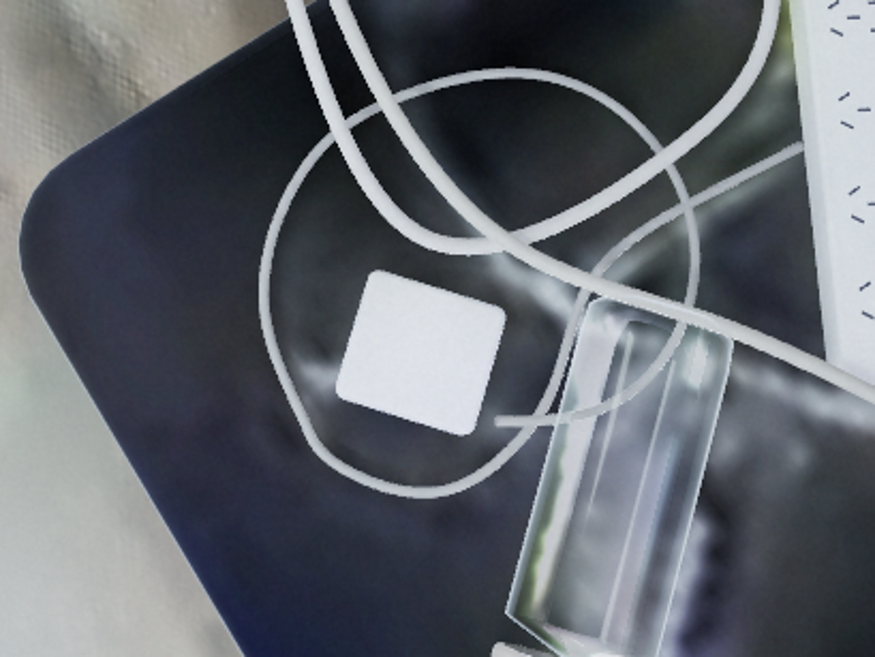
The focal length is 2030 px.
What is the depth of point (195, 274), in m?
0.891
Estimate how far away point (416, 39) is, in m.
0.913
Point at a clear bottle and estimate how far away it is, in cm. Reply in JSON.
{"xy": [610, 476], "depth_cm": 81.6}
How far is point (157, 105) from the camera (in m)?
0.913
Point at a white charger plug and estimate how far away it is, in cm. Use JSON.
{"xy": [401, 360], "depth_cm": 85.7}
